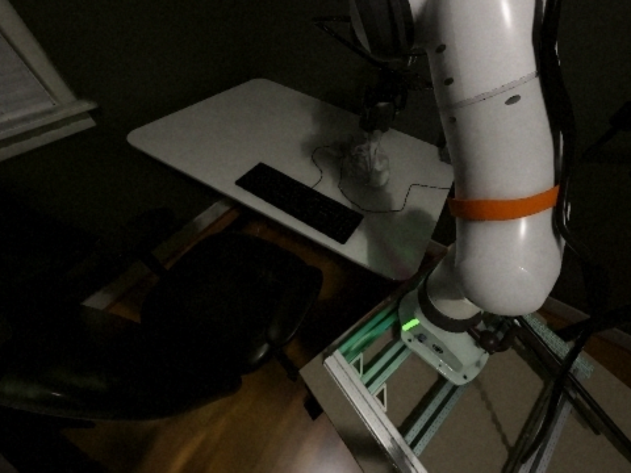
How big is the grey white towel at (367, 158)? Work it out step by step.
Real size ≈ 21.0 cm
Opposite edges: (336, 163), (388, 156)
Size in the image = sqrt((388 - 336)^2 + (163 - 156)^2) = 52 px
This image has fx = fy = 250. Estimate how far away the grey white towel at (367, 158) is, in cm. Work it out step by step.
Depth = focal length * real size / size in the image = 250 * 21.0 / 52 = 101.0 cm
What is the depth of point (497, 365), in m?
0.610
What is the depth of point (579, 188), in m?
1.050
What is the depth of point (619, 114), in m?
0.415
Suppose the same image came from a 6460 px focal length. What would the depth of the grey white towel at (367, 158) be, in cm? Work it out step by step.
Depth = focal length * real size / size in the image = 6460 * 21.0 / 52 = 2608.8 cm
